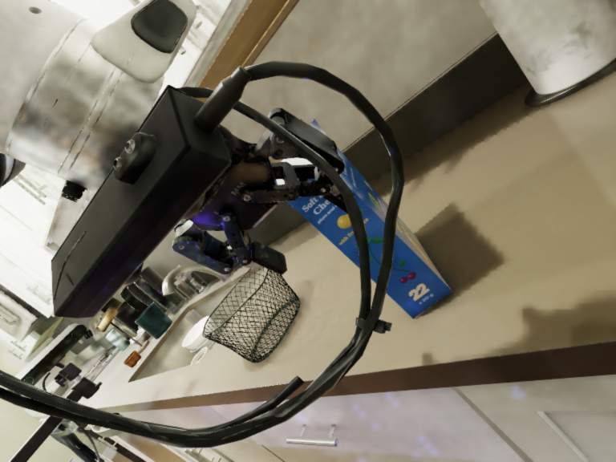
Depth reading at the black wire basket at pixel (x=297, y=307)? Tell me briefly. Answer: Depth: 26.5 inches.
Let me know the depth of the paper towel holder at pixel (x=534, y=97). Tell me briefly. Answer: About 23.0 inches.
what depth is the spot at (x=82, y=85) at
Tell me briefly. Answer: About 6.7 inches.
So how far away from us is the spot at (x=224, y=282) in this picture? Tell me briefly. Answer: Close to 55.2 inches.
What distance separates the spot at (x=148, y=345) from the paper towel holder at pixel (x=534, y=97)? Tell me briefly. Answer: My estimate is 67.2 inches.
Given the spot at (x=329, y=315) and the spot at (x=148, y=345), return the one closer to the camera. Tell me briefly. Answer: Looks like the spot at (x=329, y=315).
